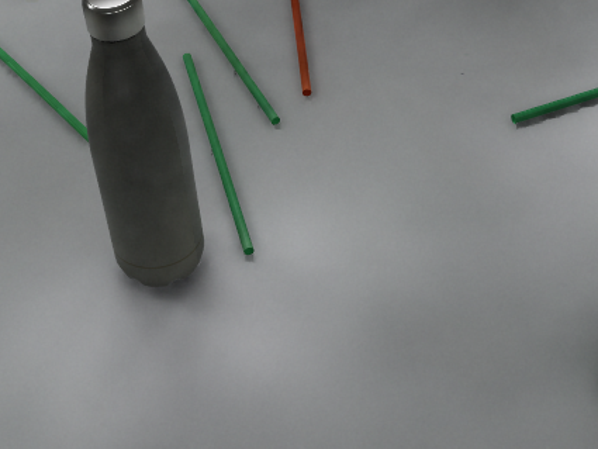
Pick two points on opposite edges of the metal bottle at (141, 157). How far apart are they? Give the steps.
Actual size ≈ 6.8 cm
Edges: (94, 167), (189, 149)
Apparent size = √((189 − 94)² + (167 − 149)²) = 97 px
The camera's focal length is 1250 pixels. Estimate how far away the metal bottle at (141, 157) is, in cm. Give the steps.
Depth = focal length × actual size / apparent size = 1250 × 6.8 / 97 = 87.6 cm
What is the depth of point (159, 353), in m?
0.897
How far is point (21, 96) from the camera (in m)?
1.133
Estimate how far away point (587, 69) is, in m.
1.085
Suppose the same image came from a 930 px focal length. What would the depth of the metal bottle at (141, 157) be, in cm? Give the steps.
Depth = focal length × actual size / apparent size = 930 × 6.8 / 97 = 65.2 cm
